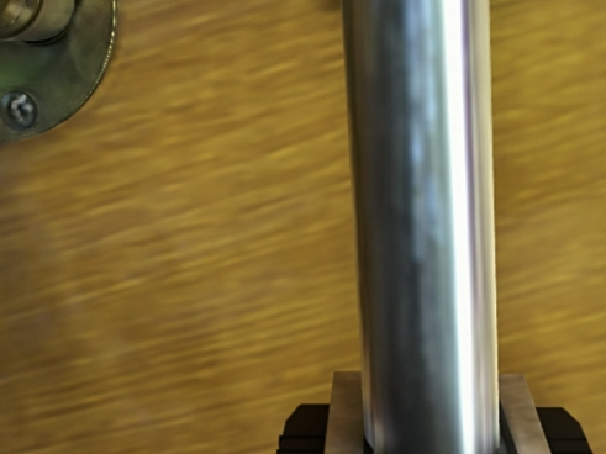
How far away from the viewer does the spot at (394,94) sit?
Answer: 10.8cm.
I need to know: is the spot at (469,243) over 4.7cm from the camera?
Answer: Yes.
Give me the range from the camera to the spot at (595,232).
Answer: 16.6cm.
